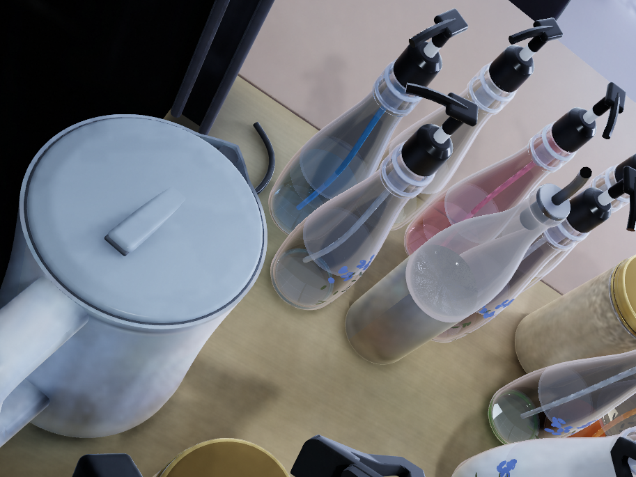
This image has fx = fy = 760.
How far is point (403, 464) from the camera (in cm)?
36.9
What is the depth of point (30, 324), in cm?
36.7
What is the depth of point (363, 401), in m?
0.715
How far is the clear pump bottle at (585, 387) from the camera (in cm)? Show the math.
Physical size ~ 5.8 cm
Endpoints: (576, 360), (596, 420)
Size in the image = sqrt((596 - 576)**2 + (420 - 360)**2) = 63 px
Depth = focal length * physical size / size in the image = 760 * 5.8 / 63 = 70.0 cm
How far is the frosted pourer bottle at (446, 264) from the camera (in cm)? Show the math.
Physical size ~ 6.9 cm
Endpoints: (429, 239), (477, 309)
Size in the image = sqrt((477 - 429)**2 + (309 - 239)**2) = 85 px
Depth = focal length * physical size / size in the image = 760 * 6.9 / 85 = 61.7 cm
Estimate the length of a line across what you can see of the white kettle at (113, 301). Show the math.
Physical size ~ 12.3 cm
Endpoints: (6, 271), (214, 330)
Size in the image = sqrt((214 - 6)**2 + (330 - 271)**2) = 216 px
